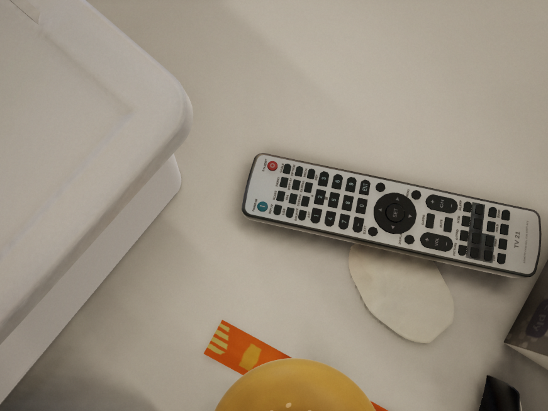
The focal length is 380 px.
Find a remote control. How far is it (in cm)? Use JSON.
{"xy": [462, 228], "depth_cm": 26.2}
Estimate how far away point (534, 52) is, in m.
0.298
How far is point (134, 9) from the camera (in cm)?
30.5
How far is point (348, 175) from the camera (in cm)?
27.0
